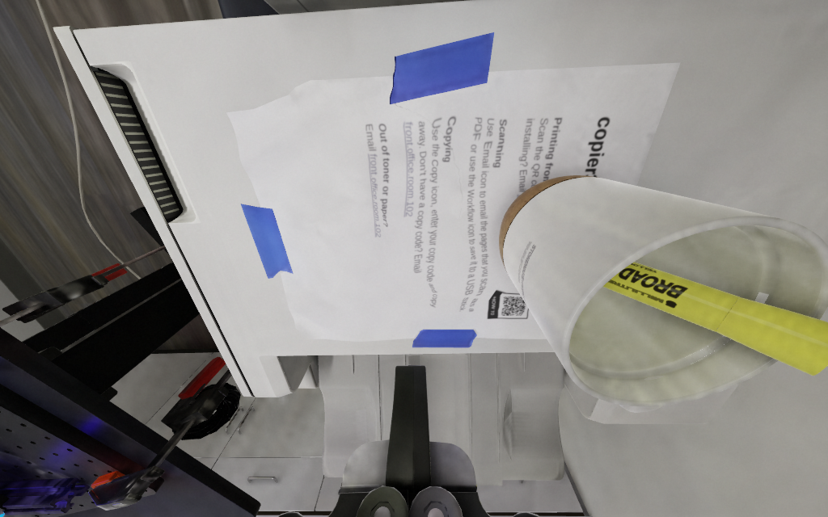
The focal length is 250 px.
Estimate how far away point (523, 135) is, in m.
0.167
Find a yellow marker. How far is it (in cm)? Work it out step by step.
Position in the image: (661, 297)
Endpoints: (664, 311), (676, 276)
Size in pixels = √((676 − 664)² + (311 − 276)²) = 37 px
True size ≈ 1.6 cm
Distance = focal length × true size / size in pixels = 250 × 1.6 / 37 = 10.8 cm
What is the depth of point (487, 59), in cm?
15.0
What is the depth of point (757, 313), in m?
0.091
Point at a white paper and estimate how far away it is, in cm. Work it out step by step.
Position in the image: (399, 266)
Endpoints: (448, 43), (481, 337)
Size in pixels = √((481 − 448)² + (337 − 43)²) = 296 px
True size ≈ 22.9 cm
Distance = focal length × true size / size in pixels = 250 × 22.9 / 296 = 19.3 cm
